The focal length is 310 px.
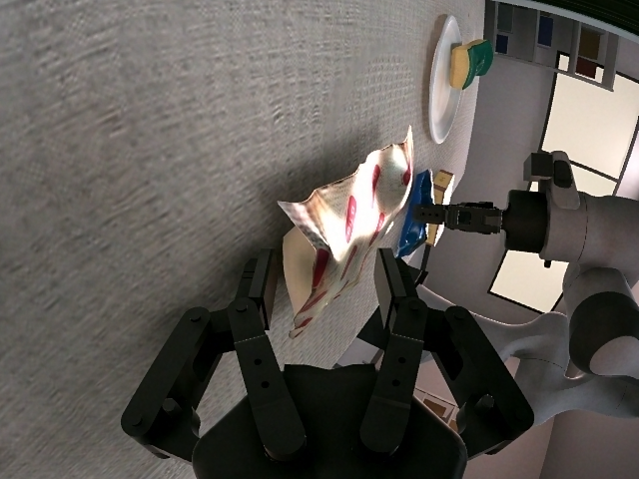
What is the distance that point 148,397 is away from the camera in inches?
3.28

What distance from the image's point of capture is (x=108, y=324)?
9.8 cm

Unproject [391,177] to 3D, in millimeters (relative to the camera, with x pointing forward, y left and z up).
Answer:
(191, -46, 39)

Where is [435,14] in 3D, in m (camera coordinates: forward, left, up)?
(0.271, -0.131, 0.253)

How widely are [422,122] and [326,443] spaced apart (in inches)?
13.50

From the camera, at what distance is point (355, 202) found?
6.23 inches

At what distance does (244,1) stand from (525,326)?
2.240 ft

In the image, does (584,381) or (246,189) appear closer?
(246,189)

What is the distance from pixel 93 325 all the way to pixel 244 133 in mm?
100

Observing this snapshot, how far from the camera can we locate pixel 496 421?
80mm

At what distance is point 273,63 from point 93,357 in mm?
147

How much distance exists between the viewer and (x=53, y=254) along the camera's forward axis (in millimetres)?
74

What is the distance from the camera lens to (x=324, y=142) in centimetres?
18.2

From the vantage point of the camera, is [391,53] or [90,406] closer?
[90,406]

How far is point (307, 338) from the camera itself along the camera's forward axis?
25.7 centimetres

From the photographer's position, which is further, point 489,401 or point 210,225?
point 210,225

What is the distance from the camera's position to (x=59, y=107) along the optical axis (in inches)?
2.43

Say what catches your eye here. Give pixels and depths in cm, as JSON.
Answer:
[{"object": "foil packet", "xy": [334, 227], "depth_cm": 14.2}, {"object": "white plate", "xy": [441, 64], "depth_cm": 32.8}, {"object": "yellow green sponge", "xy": [461, 64], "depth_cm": 33.8}]
